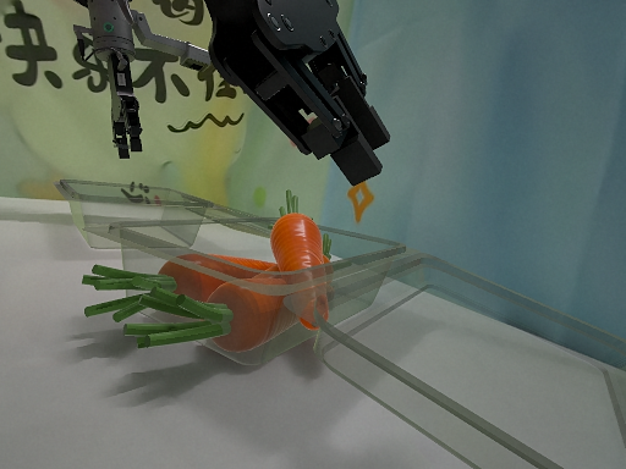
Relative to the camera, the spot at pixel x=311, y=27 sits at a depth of 14.5cm.
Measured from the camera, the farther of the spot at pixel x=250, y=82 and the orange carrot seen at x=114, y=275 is the orange carrot seen at x=114, y=275.
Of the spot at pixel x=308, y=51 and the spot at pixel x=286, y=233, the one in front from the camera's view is the spot at pixel x=308, y=51.
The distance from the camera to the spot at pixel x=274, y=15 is 12.2cm.
